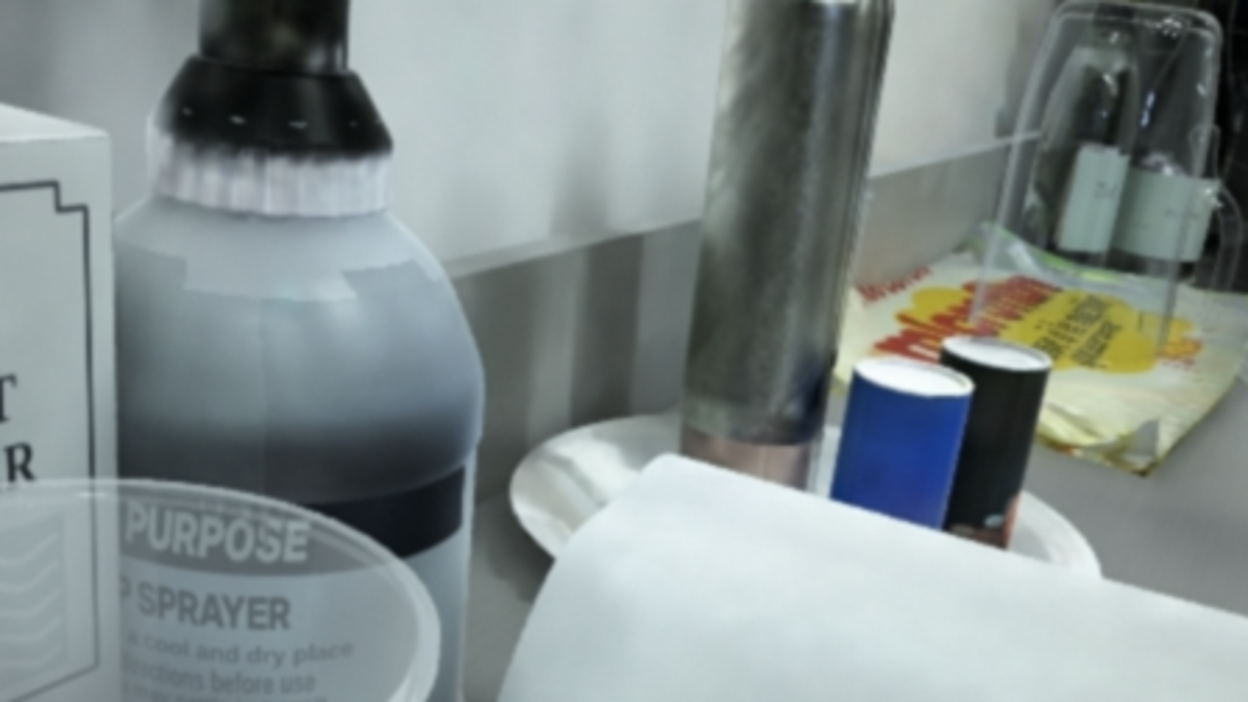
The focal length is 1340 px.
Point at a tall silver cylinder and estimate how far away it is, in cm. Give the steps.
Position in the image: (806, 126)
Opposite edges: (702, 209), (849, 231)
Size in the image = sqrt((849 - 702)^2 + (231 - 209)^2) = 149 px
Real size: about 4.9 cm
Depth = focal length * real size / size in the image = 1340 * 4.9 / 149 = 44.1 cm
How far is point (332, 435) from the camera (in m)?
0.28
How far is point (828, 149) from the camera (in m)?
0.43
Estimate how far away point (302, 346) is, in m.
0.28
